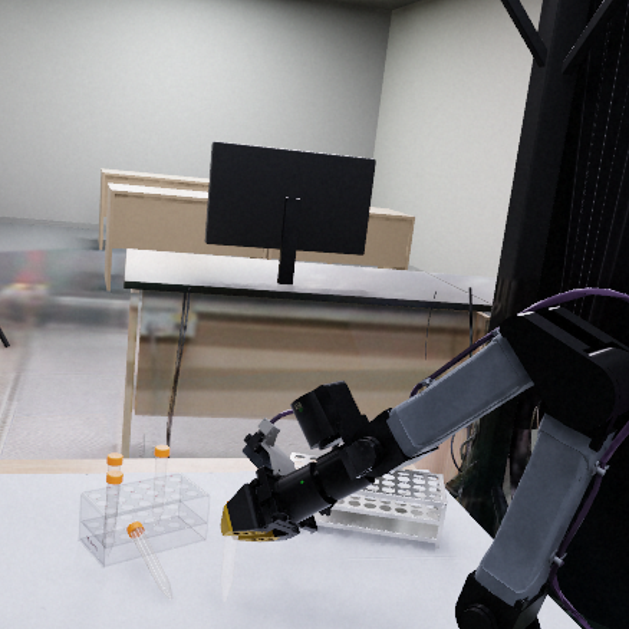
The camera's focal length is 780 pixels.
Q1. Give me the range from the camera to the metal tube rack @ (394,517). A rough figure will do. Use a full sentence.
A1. The camera sees the metal tube rack @ (394,517) at a depth of 114 cm.

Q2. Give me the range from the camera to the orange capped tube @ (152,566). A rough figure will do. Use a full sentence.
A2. The camera sees the orange capped tube @ (152,566) at a depth of 96 cm.

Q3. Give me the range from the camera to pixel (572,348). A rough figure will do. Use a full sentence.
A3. The camera sees pixel (572,348) at a depth of 68 cm.

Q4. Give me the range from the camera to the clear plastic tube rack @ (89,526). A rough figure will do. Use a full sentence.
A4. The camera sees the clear plastic tube rack @ (89,526) at a depth of 101 cm.

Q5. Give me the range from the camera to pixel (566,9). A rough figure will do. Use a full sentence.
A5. The camera sees pixel (566,9) at a depth of 205 cm.

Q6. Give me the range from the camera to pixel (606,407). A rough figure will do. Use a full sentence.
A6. The camera sees pixel (606,407) at a depth of 66 cm.

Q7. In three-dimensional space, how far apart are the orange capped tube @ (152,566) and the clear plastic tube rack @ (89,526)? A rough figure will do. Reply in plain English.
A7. Straight-line distance, the orange capped tube @ (152,566) to the clear plastic tube rack @ (89,526): 11 cm.

